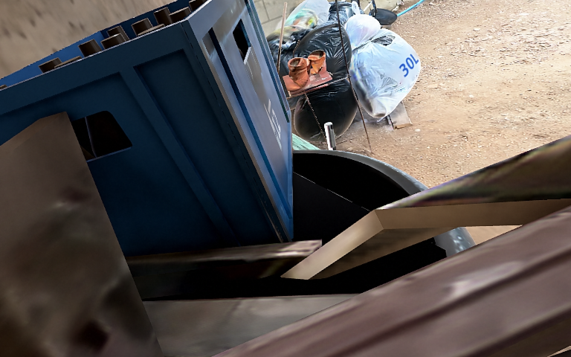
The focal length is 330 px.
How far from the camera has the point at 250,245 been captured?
0.352 m

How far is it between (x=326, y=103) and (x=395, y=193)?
1.680m

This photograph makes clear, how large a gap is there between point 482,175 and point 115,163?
308mm

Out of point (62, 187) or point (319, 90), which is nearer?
point (62, 187)

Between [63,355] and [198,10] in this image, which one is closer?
[63,355]

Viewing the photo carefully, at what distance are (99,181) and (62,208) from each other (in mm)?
109

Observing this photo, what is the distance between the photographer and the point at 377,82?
81.07 inches

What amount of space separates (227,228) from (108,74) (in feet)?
0.580

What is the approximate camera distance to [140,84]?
252 millimetres

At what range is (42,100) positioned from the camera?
0.264 meters

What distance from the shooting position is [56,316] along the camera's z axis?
0.548 feet

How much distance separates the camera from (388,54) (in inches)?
80.02

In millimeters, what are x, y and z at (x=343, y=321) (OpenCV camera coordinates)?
(30, 74, 170)

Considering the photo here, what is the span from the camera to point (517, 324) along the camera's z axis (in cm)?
14.3

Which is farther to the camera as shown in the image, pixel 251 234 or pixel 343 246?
pixel 251 234

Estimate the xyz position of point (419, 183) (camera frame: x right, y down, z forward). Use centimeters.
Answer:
(16.4, 0.6, 40.0)

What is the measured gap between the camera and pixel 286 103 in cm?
65.3
